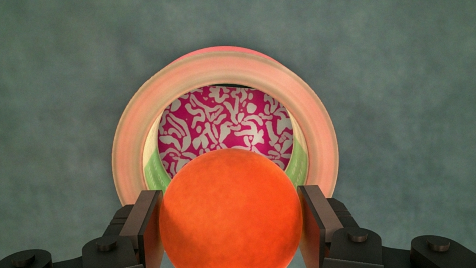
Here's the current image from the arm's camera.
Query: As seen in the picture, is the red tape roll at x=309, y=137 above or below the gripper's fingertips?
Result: above
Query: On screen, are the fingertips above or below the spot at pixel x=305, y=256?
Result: above
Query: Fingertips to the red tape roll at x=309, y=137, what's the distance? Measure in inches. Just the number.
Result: 2.3
